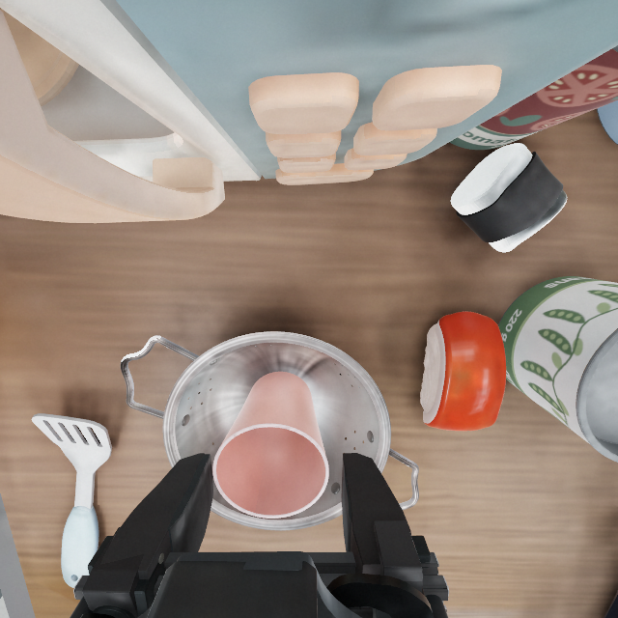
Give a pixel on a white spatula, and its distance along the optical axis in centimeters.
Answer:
(77, 520), 18.1 centimeters

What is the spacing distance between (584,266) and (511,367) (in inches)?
2.42

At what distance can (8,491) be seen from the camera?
0.18 meters

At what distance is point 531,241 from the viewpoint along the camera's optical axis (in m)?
0.15

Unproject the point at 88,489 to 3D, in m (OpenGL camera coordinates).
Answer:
(-0.126, -0.103, -0.180)

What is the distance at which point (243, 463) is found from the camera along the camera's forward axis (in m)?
0.14

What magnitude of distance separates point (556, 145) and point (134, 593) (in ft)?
0.72

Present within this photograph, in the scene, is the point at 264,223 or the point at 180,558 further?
the point at 264,223

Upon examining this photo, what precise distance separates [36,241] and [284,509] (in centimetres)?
16.4

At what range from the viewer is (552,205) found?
11.6 centimetres

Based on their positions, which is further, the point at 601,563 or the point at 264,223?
the point at 601,563

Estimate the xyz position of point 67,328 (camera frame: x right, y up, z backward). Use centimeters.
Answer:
(-12.3, -1.0, -15.9)

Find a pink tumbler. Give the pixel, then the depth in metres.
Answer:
(286, 480), 0.137 metres

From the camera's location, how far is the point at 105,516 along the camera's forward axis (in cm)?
19.0

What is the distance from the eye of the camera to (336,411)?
0.529ft

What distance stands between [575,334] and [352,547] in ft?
0.36

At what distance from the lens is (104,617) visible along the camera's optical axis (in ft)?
0.25

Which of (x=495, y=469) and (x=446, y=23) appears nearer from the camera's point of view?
(x=446, y=23)

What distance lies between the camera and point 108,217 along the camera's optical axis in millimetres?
57
